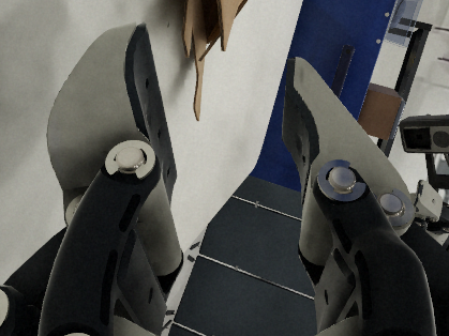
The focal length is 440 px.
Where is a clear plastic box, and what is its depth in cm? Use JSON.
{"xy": [398, 27], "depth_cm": 75.4}
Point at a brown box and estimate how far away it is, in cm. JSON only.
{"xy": [378, 96], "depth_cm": 80.3}
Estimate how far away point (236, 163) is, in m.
0.55
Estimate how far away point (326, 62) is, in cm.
81.1
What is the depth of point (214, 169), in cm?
43.0
